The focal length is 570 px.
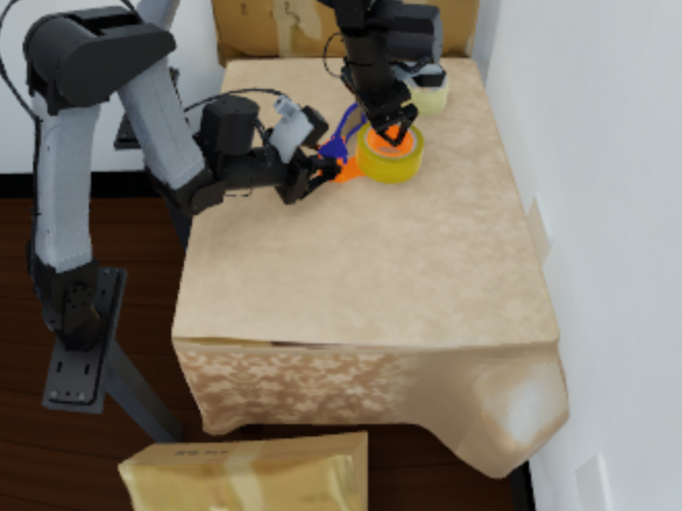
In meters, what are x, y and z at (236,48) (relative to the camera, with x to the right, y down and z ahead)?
(-0.207, -0.401, 1.047)

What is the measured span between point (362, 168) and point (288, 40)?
355mm

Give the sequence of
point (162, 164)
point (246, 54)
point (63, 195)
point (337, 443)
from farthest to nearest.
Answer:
point (246, 54) > point (337, 443) > point (162, 164) > point (63, 195)

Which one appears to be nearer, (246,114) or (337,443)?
(246,114)

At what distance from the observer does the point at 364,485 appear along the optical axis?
84.0 centimetres

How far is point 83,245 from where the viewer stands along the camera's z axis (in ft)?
1.895

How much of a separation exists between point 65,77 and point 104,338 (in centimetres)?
36.8

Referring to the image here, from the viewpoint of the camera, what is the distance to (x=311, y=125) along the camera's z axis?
724mm

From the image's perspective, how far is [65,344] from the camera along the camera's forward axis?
0.658 m

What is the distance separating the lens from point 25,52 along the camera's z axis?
1.500 ft

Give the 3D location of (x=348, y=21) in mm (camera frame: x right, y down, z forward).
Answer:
(8, -276, 633)

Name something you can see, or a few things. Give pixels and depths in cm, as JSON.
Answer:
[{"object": "white wall plate", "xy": [590, 478], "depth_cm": 65.2}, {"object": "yellow tape roll", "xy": [383, 168], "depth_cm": 83.3}]

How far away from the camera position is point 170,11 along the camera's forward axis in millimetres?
755

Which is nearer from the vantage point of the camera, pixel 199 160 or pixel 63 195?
pixel 63 195

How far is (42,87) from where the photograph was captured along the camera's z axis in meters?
0.478

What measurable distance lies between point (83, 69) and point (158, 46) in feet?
0.264

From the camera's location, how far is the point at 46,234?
1.786 ft

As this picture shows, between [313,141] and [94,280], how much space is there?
0.335 meters
